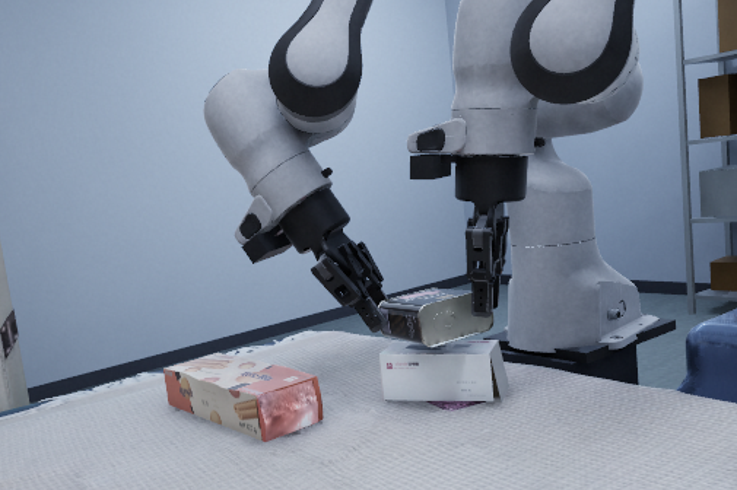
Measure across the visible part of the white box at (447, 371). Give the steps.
Real size ≈ 14.5 cm
Opposite edges: (379, 371), (506, 371)
Apparent size = 506 - 379 = 127 px
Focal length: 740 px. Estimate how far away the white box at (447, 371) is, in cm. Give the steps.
Depth = focal length · real size / apparent size = 740 · 14.5 / 127 = 84.5 cm
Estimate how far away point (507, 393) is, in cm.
85.4
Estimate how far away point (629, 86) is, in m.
0.879
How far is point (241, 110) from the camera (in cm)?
85.4
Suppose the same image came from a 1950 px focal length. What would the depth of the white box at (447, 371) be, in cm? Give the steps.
Depth = focal length · real size / apparent size = 1950 · 14.5 / 127 = 222.6 cm
